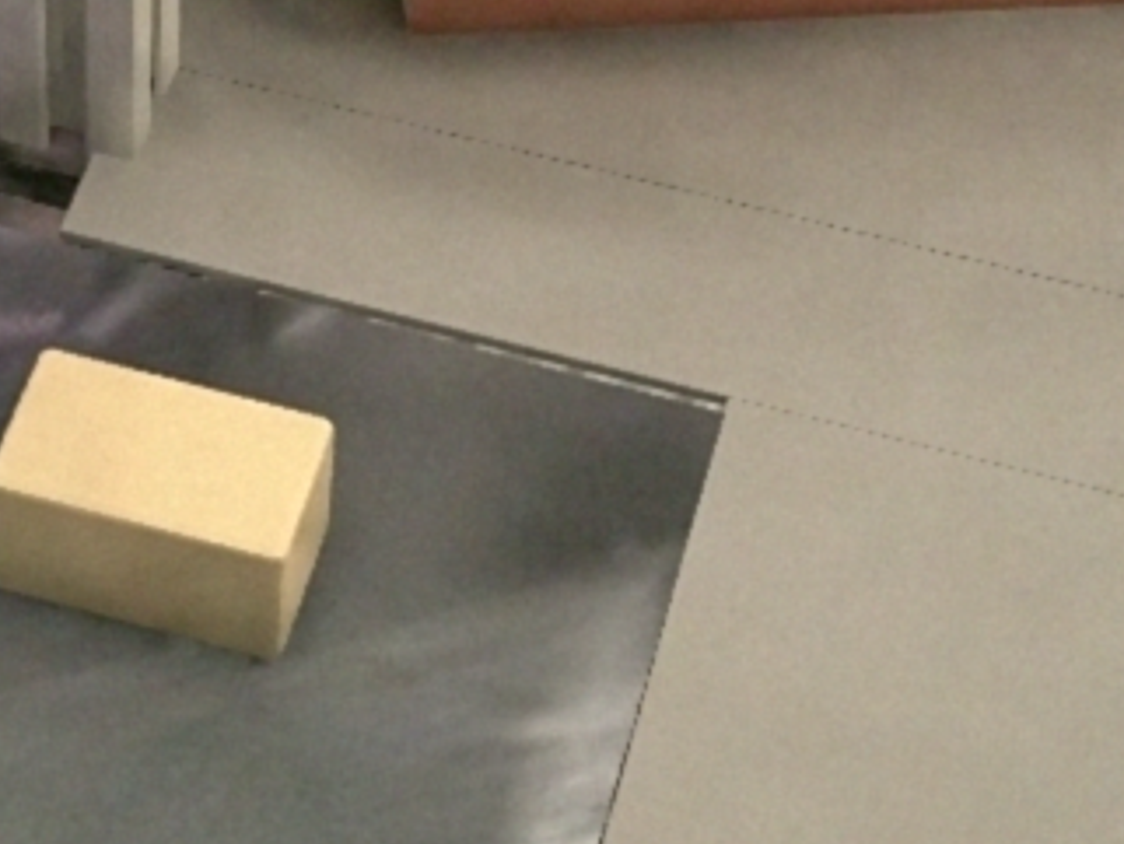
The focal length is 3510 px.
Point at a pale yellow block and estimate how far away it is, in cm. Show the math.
Pixel: (141, 481)
Opposite edges: (126, 621), (187, 382)
Size in the image = sqrt((187 - 126)^2 + (621 - 382)^2) = 247 px
Physical size ≈ 6.0 cm
Distance = focal length * physical size / size in the image = 3510 * 6.0 / 247 = 85.3 cm
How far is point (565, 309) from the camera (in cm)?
91.7
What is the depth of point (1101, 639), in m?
0.86
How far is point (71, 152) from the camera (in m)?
0.95
